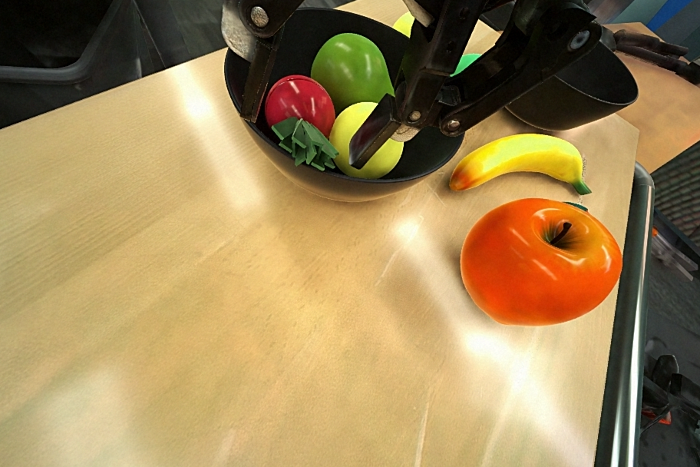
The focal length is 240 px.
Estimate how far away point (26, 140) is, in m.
0.165
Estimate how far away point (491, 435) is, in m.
0.156
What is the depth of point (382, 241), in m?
0.196
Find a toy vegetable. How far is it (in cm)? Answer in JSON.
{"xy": [290, 120], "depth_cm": 14.3}
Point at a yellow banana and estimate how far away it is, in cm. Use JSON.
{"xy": [512, 153], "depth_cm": 22.7}
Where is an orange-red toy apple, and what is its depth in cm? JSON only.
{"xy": [553, 251], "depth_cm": 12.1}
